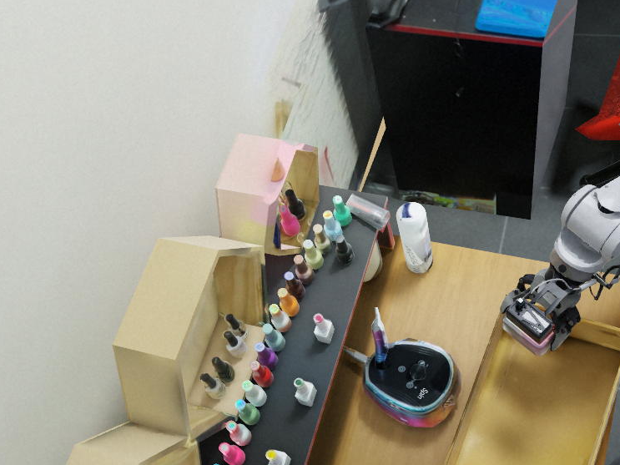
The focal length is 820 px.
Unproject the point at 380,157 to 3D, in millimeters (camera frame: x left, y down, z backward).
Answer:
(-240, -253, -2759)

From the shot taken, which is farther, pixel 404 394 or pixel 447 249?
pixel 447 249

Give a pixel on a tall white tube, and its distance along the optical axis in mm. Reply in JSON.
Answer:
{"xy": [412, 240], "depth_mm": 1492}

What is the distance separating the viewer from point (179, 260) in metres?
1.185

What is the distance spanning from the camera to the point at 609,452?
2150 mm

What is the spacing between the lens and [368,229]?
1490 mm

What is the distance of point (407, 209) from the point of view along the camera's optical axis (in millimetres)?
1462

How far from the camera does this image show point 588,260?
4.047ft

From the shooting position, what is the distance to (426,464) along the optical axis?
1432mm

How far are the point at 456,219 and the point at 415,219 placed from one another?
1173mm

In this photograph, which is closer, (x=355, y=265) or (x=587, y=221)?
(x=587, y=221)

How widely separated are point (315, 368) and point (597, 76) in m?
1.827

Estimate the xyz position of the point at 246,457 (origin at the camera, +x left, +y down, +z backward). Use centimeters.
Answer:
(10.4, 36.9, -133.0)

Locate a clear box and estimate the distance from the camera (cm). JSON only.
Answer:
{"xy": [364, 213], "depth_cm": 148.5}

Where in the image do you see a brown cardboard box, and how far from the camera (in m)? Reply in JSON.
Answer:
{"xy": [549, 411], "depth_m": 1.431}

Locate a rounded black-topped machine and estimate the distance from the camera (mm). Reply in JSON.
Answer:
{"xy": [425, 377], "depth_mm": 1414}

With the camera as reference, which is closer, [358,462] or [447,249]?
[358,462]

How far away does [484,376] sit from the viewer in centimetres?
145.7

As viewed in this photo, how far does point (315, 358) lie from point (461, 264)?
1.297ft

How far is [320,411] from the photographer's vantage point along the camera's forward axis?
1344 mm

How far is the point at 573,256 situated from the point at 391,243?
0.468 m
